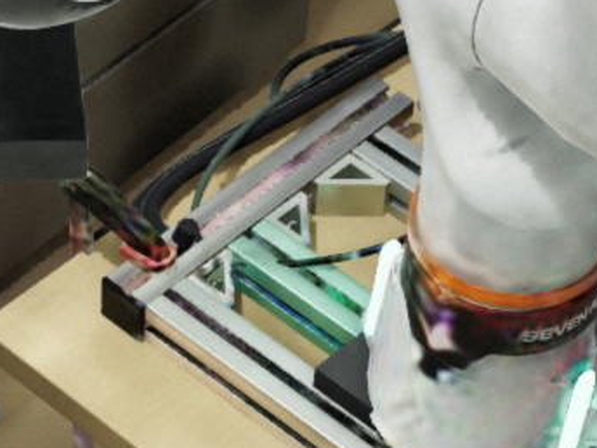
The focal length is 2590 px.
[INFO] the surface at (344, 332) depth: 5.5 ft.
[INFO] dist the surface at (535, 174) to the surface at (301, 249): 1.0 ft.
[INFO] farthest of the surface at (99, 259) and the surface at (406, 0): The surface at (99, 259).
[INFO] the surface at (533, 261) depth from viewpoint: 4.8 ft.
